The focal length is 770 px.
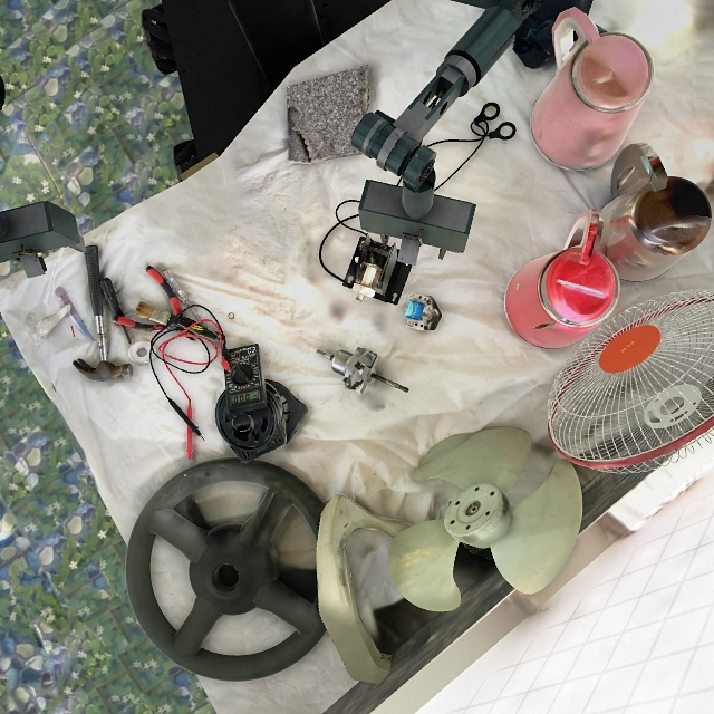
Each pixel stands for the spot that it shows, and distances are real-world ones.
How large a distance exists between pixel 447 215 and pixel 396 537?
61.0 centimetres

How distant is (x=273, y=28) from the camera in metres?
1.433

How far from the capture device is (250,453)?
4.556ft

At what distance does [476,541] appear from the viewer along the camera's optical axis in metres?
1.214

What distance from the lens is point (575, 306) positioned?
1152mm

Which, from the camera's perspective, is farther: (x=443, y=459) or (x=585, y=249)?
(x=443, y=459)

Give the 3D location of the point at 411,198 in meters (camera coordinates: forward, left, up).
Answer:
(0.937, -0.066, 0.194)

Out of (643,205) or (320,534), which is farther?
(320,534)

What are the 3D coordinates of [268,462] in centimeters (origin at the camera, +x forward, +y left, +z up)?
(141.9, 16.4, -19.5)

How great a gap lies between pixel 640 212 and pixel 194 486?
2.940 feet

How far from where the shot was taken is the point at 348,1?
1.752m

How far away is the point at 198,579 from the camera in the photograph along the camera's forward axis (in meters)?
1.376

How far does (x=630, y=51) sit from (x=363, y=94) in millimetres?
481

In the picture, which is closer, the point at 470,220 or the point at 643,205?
the point at 470,220

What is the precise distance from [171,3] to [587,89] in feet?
3.554

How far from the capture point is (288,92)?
1.428m

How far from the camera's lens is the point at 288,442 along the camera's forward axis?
1.408 m
